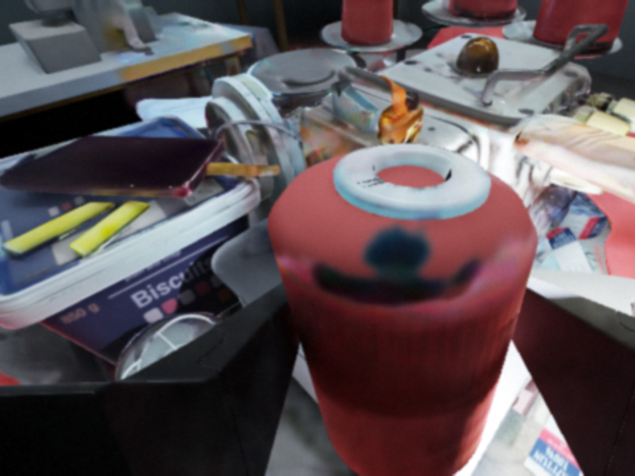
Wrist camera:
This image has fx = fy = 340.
Seen from the camera, the red thread cone at (445, 290) lies at a depth of 59 millimeters.
From the red thread cone at (445, 290) to the smartphone at (90, 164) it is 322 millimeters.
Pixel (484, 65) has a depth from the camera of 198 millimeters.
The distance separating pixel (87, 279) and pixel (610, 324) is roughly 275 millimeters.
In camera coordinates, the smartphone at (90, 164) has a depth of 300 millimeters.
Seen from the camera, pixel (274, 376) lies at a depth of 83 millimeters.
Of pixel (577, 229) and pixel (87, 279), the one with the larger depth is pixel (577, 229).
